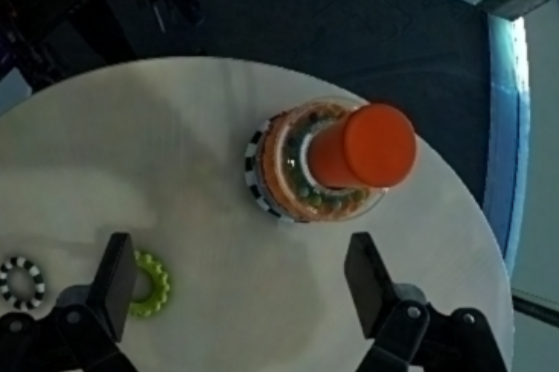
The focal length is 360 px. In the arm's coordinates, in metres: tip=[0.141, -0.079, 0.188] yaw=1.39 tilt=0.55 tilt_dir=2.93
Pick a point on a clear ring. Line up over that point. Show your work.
Clear ring: at (302, 188)
Where the gripper would land: (229, 205)
Offset right in the picture ≈ 0.041 m
Offset up in the picture ≈ 0.018 m
Picture right, in the arm's axes = (cos(yaw), sin(yaw)) = (cos(1.39), sin(1.39)) = (0.180, 0.984)
Picture up, in the arm's axes = (-sin(yaw), cos(yaw)) = (-0.984, 0.180)
Move = offset right · picture right + offset up · picture up = 0.041 · (0.180, 0.984) + 0.018 · (-0.984, 0.180) = (-0.010, 0.044) m
New position = tip + move = (0.141, -0.079) + (-0.010, 0.044) = (0.131, -0.035) m
Length of the move = √((-0.010)² + 0.044²) = 0.045 m
Already lined up (within 0.02 m)? 0.045 ≥ 0.02, so no
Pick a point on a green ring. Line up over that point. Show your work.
Green ring: at (160, 282)
Where the gripper would land: (229, 205)
Offset right in the picture ≈ -0.067 m
Offset up in the picture ≈ -0.074 m
Picture right, in the arm's axes = (cos(yaw), sin(yaw)) = (cos(1.39), sin(1.39)) = (0.180, 0.984)
Picture up, in the arm's axes = (-sin(yaw), cos(yaw)) = (-0.984, 0.180)
Move = offset right · picture right + offset up · picture up = -0.067 · (0.180, 0.984) + (-0.074) · (-0.984, 0.180) = (0.061, -0.079) m
New position = tip + move = (0.141, -0.079) + (0.061, -0.079) = (0.202, -0.158) m
Length of the move = √(0.061² + (-0.079)²) = 0.100 m
Already lined up (within 0.02 m)? 0.100 ≥ 0.02, so no
